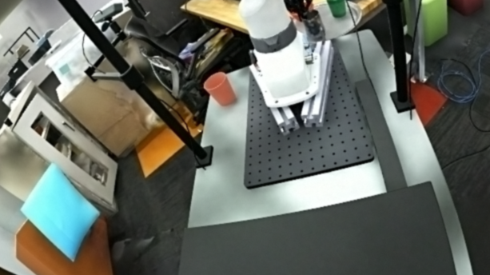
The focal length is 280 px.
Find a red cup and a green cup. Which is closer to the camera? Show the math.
Red cup: at (224, 96), depth ≈ 85.5 cm
Green cup: at (335, 5), depth ≈ 95.1 cm
Depths: 85.5 < 95.1
Answer: red cup
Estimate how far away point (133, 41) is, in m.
2.116
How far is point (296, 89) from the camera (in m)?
0.662
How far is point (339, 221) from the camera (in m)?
0.430
